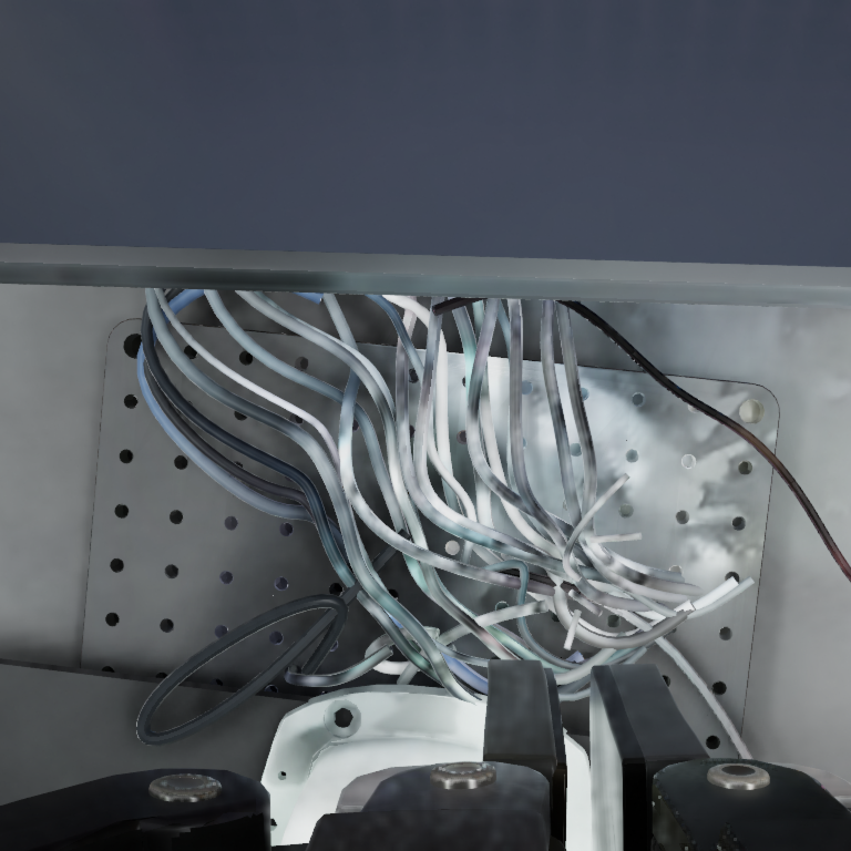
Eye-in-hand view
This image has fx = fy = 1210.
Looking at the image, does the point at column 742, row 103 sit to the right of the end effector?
yep
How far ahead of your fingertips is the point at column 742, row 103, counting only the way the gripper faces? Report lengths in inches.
6.5 inches
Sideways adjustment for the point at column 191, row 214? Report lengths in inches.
2.8 inches left
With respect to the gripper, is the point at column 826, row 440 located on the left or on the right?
right
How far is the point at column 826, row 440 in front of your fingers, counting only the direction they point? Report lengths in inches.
16.8 inches
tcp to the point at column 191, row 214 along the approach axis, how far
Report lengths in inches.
4.6 inches
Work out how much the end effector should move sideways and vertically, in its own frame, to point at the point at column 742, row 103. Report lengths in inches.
1.9 inches right, 4.3 inches up
